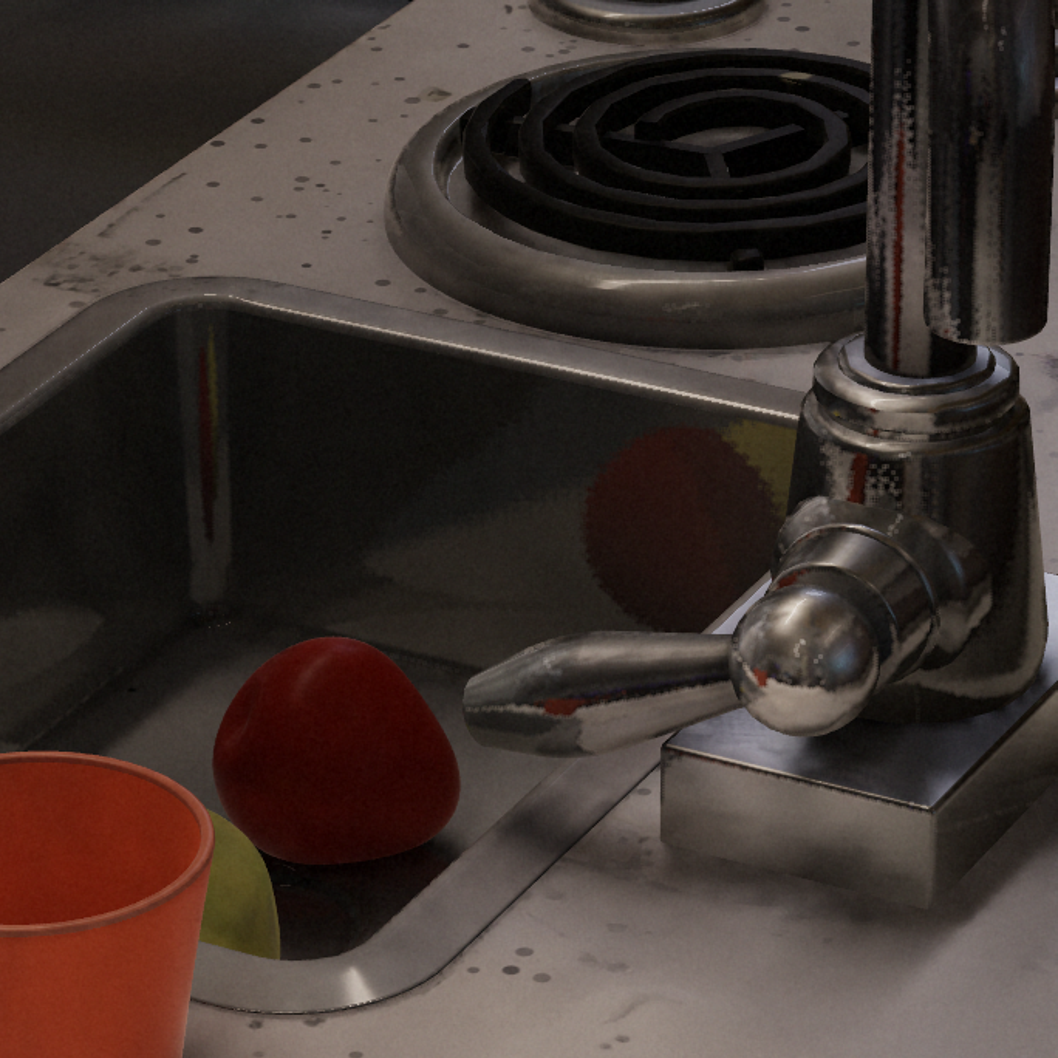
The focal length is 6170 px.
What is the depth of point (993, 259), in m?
0.924
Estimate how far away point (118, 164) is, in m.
2.752
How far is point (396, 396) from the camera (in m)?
1.228
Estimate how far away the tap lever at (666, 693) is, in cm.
104.2
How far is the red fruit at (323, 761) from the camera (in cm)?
115.4
